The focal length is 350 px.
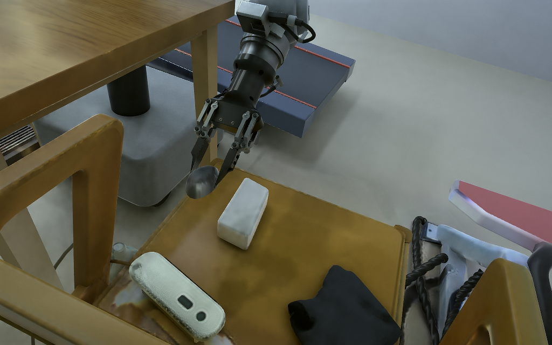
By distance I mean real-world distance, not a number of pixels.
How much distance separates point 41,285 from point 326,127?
1.58 meters

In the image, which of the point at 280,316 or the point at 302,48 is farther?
the point at 302,48

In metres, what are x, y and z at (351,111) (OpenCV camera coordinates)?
(0.417, -0.337, 1.922)

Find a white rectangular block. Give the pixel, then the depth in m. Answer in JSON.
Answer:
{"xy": [243, 204], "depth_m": 0.660}

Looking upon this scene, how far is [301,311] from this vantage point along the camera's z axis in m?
0.54

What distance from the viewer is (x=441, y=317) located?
3.466ft

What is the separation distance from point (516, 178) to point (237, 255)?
5.264ft

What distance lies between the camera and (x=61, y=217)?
115.0cm

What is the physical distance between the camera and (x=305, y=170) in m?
1.50

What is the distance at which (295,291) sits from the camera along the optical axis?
1.935 feet

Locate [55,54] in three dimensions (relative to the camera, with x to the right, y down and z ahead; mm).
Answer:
(-284, -151, 449)

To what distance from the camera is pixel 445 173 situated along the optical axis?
162.0 centimetres

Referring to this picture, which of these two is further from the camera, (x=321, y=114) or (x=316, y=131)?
(x=321, y=114)

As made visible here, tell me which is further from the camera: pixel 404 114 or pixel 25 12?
pixel 404 114

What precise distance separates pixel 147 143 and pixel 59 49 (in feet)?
2.14

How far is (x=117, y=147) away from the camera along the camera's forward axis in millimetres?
487

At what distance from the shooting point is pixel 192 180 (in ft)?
1.56

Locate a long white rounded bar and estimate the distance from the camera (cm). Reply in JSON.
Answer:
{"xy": [196, 321], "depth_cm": 47.5}

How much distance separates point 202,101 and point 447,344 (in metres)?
0.69
